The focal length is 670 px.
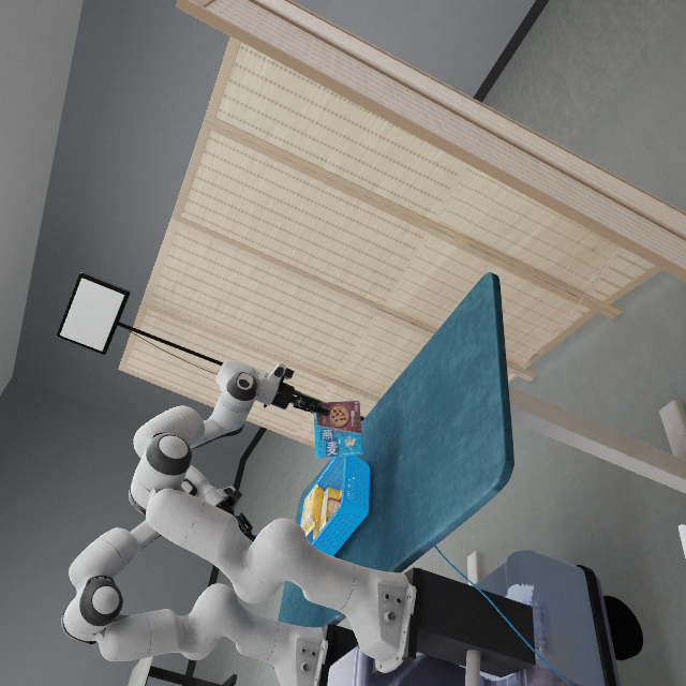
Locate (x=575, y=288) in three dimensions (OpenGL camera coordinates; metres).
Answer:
(0.876, 0.204, -2.529)

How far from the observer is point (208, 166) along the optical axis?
237.2cm

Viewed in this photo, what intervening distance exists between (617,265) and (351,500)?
1267 millimetres

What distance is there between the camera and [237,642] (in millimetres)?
1849

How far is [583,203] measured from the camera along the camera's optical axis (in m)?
1.28

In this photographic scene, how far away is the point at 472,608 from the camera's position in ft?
5.29

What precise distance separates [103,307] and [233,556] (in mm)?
1456

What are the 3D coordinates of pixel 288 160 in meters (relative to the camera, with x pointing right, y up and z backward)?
(-0.185, 0.624, -2.289)

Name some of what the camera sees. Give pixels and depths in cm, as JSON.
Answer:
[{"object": "lamp stand", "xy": [90, 317], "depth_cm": 263.0}, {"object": "snack box", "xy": [340, 423], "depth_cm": 200.3}, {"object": "yellow snack bag", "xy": [309, 506], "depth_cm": 222.2}]

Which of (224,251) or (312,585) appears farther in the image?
(224,251)

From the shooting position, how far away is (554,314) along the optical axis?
266.4 cm

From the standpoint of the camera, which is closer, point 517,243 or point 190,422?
point 190,422

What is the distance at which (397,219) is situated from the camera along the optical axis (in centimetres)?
241.6

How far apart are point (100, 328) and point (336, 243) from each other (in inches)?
38.98

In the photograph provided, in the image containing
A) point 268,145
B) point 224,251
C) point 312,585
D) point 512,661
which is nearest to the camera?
point 312,585

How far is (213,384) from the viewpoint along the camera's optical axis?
129.41 inches

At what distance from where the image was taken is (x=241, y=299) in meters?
2.86

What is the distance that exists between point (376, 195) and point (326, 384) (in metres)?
1.12
